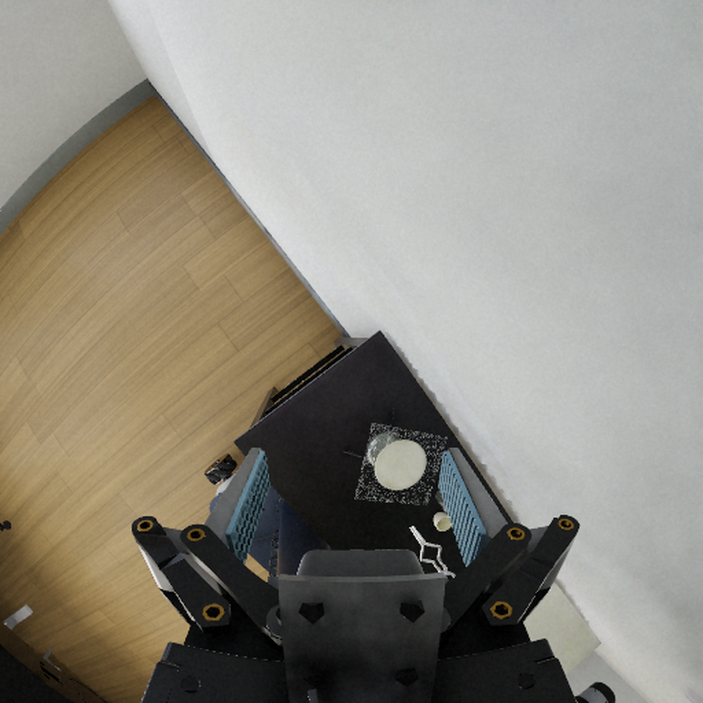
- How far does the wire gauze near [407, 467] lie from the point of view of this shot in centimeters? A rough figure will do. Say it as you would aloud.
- Sixty-four centimetres
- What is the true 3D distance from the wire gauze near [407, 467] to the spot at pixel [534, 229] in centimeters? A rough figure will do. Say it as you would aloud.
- Fifty-three centimetres
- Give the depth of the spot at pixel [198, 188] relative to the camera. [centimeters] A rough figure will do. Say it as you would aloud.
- One hundred thirty-eight centimetres
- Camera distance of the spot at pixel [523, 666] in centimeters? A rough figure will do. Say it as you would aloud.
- Five centimetres
